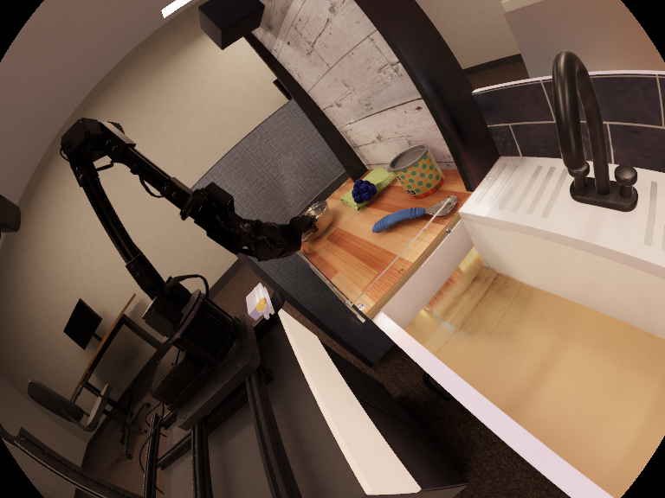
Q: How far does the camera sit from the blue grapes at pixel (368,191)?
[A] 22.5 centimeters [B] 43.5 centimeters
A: B
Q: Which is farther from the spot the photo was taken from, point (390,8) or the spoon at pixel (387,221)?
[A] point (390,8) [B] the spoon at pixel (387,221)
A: B
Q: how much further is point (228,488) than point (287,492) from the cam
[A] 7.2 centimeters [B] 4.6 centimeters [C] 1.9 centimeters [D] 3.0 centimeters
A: A
